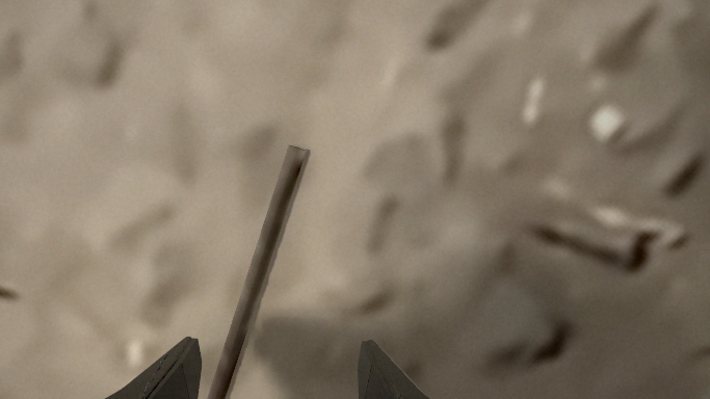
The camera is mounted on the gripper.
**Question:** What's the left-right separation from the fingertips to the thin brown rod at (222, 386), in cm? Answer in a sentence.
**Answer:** Measured sideways from the fingers, the position of the thin brown rod at (222, 386) is 1.7 cm left.

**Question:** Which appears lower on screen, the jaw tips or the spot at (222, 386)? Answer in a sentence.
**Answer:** In the image, the spot at (222, 386) appears lower than the jaw tips.

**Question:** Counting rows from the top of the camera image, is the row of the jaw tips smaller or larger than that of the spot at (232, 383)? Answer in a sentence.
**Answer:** The row number is smaller for the jaw tips.

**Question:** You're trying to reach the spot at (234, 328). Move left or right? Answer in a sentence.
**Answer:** In this image, the spot at (234, 328) sits on the gripper's left.

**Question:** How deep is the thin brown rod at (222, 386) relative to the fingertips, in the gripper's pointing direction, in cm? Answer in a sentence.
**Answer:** The remaining forward travel before the fingers are even with the thin brown rod at (222, 386) is 0.6 cm.

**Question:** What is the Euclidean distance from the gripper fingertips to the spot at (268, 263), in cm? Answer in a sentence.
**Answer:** Distance from the claw tips to the spot at (268, 263) is estimated at 2.4 cm.

